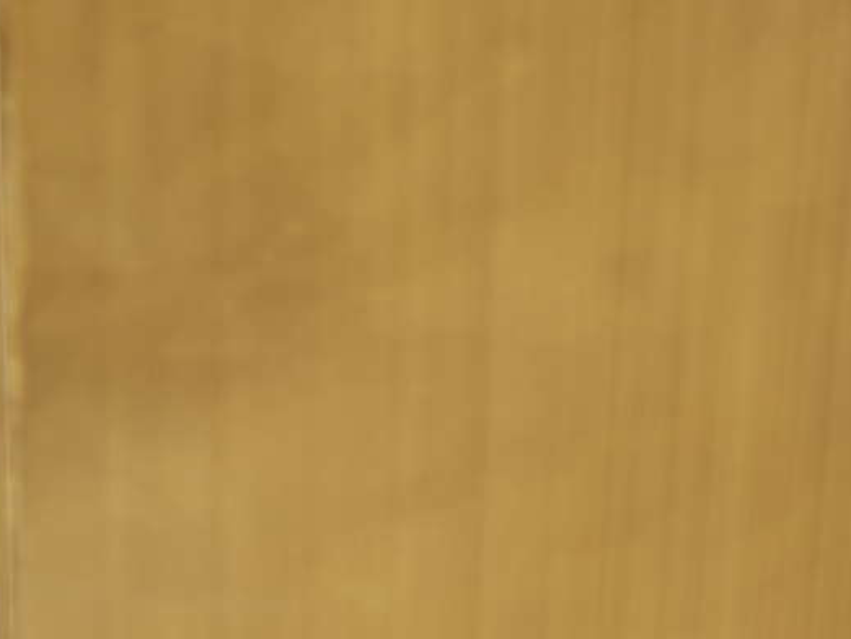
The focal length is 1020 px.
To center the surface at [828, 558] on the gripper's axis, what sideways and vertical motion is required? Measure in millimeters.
It's 85 millimeters to the right and 45 millimeters down.

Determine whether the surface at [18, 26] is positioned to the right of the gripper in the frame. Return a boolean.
False

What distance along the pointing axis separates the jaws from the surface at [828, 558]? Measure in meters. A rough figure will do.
Something like 0.08 meters.

